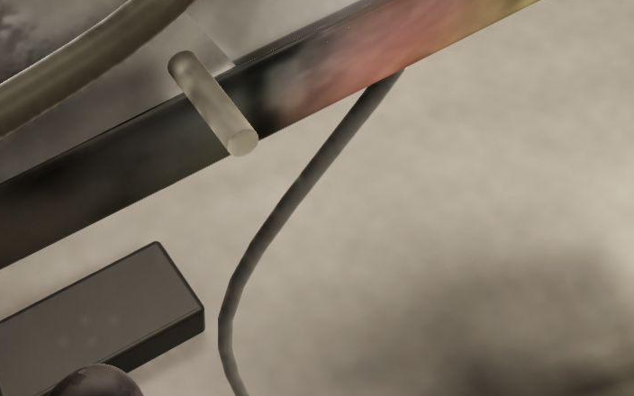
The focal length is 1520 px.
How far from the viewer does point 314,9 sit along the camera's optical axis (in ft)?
0.836

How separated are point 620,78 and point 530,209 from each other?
0.511 ft

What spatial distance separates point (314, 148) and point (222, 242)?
11.4 cm

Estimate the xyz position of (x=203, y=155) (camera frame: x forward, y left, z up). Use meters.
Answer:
(0.262, 0.020, 0.007)

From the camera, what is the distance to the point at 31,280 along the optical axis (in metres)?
1.143

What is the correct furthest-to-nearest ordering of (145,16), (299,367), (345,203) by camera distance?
(345,203) > (299,367) > (145,16)

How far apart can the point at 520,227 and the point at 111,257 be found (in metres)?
0.316

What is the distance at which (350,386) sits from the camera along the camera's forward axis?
110.4 cm

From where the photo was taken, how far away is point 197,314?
1.091m

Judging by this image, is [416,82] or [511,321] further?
[416,82]

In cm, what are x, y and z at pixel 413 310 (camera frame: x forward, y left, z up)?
(114.0, -7.2, -8.4)

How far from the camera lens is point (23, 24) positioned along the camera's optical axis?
250mm

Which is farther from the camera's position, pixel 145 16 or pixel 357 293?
pixel 357 293

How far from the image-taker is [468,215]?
1.188 metres

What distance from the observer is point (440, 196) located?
119.6 cm

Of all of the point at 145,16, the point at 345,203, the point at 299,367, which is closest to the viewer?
the point at 145,16

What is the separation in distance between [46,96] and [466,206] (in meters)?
0.988

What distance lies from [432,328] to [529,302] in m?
0.077

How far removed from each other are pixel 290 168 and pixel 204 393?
206mm

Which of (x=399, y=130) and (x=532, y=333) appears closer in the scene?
(x=532, y=333)

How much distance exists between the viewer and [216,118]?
0.704 ft

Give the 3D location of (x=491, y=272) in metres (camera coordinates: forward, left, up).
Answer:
(1.161, -0.133, -0.057)

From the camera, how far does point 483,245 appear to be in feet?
3.850
